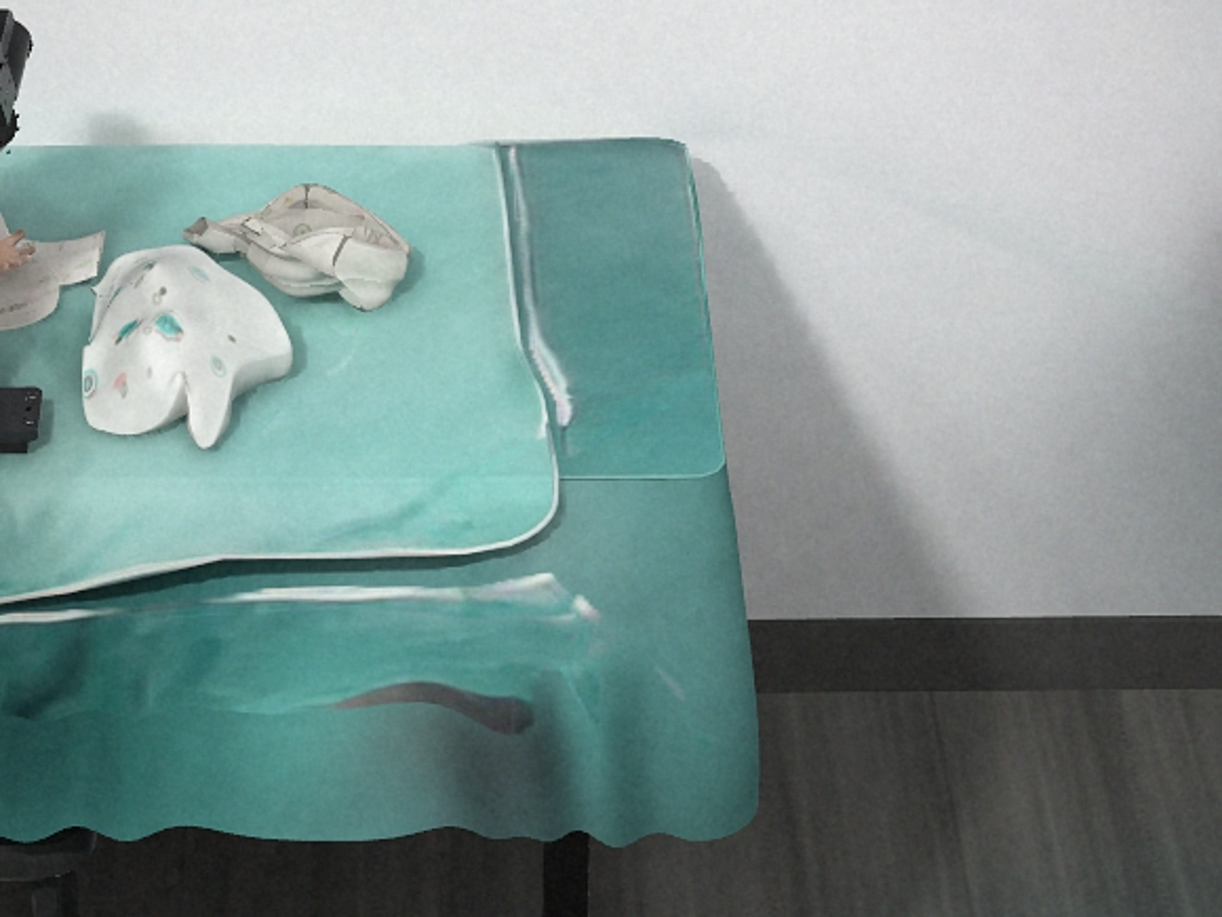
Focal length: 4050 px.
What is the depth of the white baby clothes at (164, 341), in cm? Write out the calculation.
Actual span: about 17.2 cm
Endpoints: (90, 329), (292, 363)
Span in pixels = sqrt((292 - 90)^2 + (363 - 329)^2) = 205 px
Distance from the camera = focal length * actual span / span in pixels = 4050 * 17.2 / 205 = 339.8 cm
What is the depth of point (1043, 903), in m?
3.891
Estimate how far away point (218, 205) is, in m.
3.655
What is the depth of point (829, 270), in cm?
390.9
